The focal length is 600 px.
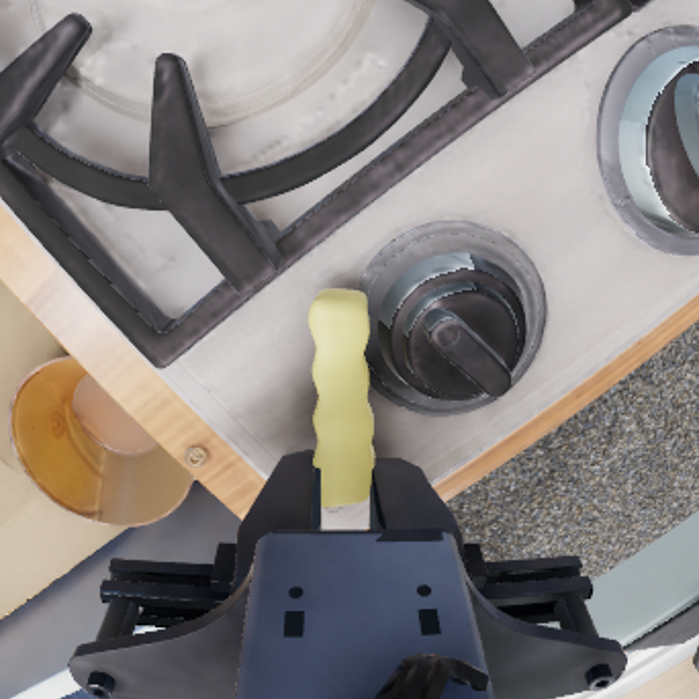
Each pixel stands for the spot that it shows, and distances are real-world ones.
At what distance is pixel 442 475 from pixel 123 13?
0.460 ft

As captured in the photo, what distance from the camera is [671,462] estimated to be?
843 millimetres

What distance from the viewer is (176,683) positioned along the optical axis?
0.090 meters

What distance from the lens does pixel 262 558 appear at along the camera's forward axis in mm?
74

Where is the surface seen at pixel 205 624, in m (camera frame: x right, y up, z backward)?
(-0.022, -0.042, -0.084)

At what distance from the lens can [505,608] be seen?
11.2 centimetres

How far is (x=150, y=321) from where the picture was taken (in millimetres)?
130

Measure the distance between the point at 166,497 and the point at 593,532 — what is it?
0.826 m

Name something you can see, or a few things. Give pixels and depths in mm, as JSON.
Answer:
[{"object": "yellow fry", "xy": [352, 434], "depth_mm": 135}, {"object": "knob", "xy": [452, 325], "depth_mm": 120}]

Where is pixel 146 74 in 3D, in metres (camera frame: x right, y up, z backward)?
(-0.042, 0.057, -0.111)

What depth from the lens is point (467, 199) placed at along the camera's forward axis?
0.133m

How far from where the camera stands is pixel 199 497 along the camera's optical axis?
0.272m

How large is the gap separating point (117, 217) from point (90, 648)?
0.309 feet

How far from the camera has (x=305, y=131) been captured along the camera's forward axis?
12.7cm

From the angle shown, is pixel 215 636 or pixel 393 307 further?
pixel 393 307

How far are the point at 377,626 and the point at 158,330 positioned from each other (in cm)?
8.9

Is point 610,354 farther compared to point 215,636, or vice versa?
point 610,354
